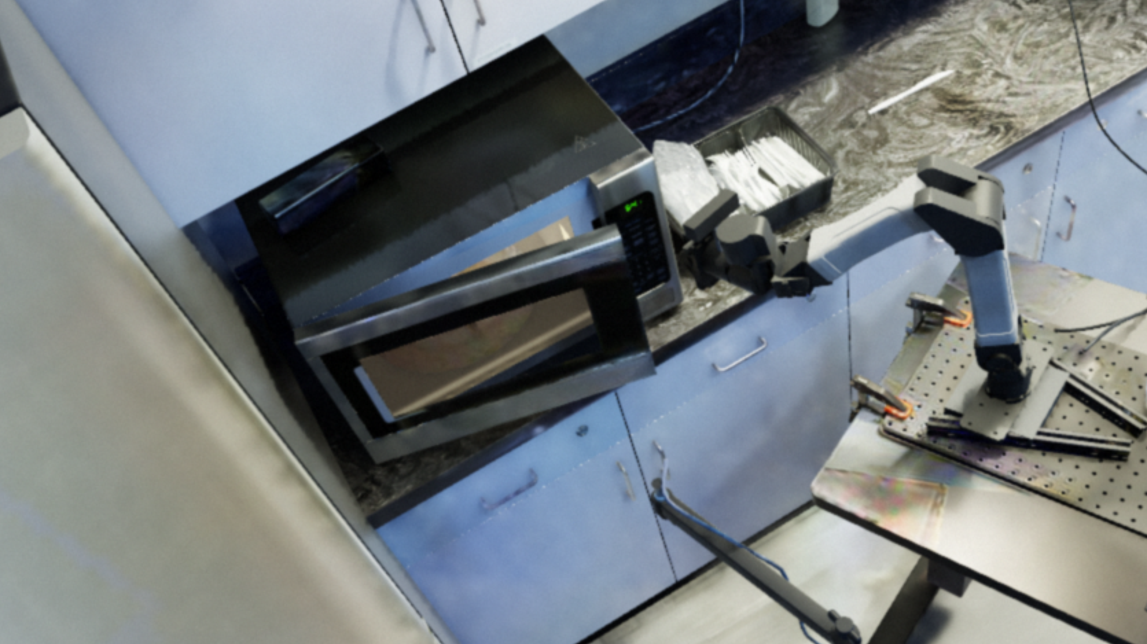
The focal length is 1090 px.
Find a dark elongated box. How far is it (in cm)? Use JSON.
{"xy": [301, 205], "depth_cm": 169.4}
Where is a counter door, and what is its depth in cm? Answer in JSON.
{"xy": [502, 613], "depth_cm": 224.5}
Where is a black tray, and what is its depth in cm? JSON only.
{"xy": [797, 136], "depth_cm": 199.1}
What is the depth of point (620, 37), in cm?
213.7
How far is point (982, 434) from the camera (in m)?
1.66
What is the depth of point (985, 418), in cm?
167.4
